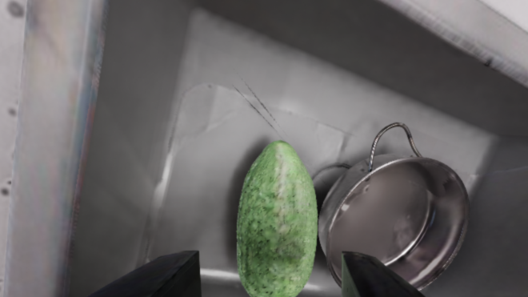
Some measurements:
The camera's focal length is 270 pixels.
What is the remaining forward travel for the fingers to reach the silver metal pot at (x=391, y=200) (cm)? 8.8
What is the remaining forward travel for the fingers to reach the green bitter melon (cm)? 2.8
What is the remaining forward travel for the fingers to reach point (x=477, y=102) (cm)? 4.7
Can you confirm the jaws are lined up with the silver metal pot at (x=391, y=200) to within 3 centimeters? nope
